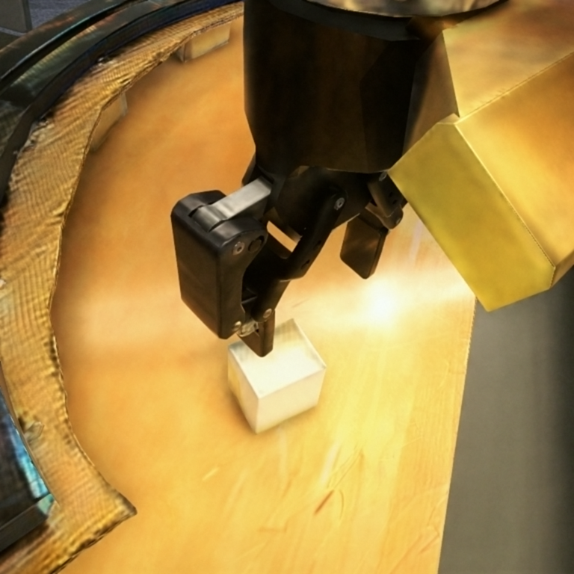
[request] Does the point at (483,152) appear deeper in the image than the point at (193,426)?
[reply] no
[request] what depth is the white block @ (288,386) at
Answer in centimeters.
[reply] 30.6 centimeters
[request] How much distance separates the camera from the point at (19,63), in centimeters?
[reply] 45.2 centimeters
